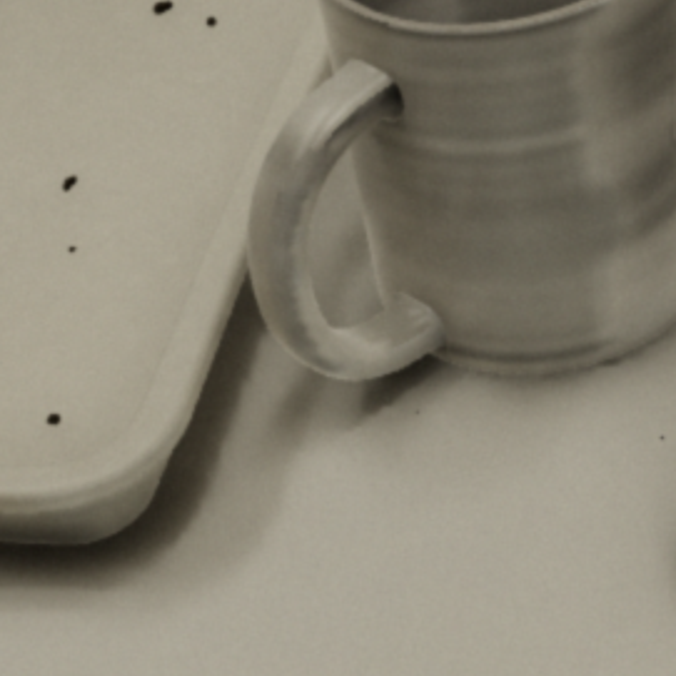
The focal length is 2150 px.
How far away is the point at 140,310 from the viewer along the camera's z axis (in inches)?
21.05

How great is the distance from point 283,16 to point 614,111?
0.195 meters

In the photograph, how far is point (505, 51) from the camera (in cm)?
44.0

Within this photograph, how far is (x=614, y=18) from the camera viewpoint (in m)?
0.443

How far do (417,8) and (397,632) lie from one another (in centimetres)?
15.7

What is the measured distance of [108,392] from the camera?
1.682ft

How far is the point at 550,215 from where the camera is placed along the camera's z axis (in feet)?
1.532

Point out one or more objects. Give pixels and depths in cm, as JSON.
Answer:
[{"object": "grey mug", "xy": [579, 48], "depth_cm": 44.3}]

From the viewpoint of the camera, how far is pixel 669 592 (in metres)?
0.440

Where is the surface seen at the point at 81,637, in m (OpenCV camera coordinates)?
(-0.055, 0.064, 0.460)

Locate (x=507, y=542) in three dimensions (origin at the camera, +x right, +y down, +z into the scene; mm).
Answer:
(36, 44, 459)

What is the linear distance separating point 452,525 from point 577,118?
0.091 metres

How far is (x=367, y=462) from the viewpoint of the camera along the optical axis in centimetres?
48.5

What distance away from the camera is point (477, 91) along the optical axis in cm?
44.7
